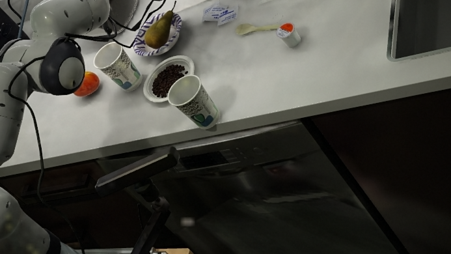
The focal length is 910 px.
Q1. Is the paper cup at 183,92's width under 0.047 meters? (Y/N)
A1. N

